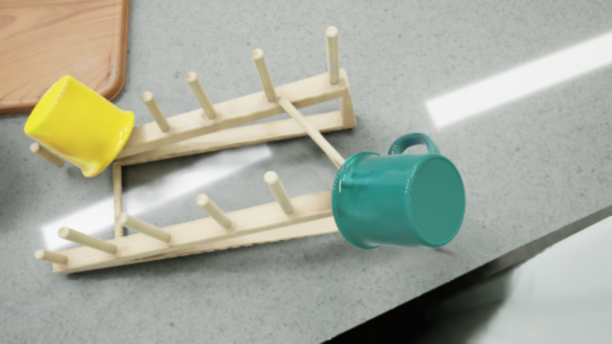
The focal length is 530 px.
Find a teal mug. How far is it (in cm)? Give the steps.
Location: (419, 194)
Opposite edges: (332, 192), (464, 190)
Size in pixels = √((464 - 332)² + (192 - 190)²) = 132 px
True size ≈ 9.9 cm
Distance = focal length × true size / size in pixels = 530 × 9.9 / 132 = 39.8 cm
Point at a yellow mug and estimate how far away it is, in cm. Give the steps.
Location: (97, 133)
Opposite edges: (43, 97), (119, 151)
Size in pixels = √((119 - 43)² + (151 - 97)²) = 93 px
True size ≈ 9.1 cm
Distance = focal length × true size / size in pixels = 530 × 9.1 / 93 = 51.9 cm
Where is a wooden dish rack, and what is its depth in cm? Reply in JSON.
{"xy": [152, 137], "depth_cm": 51.9}
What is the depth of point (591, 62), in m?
0.563
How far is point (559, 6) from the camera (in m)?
0.587
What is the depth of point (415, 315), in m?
1.262
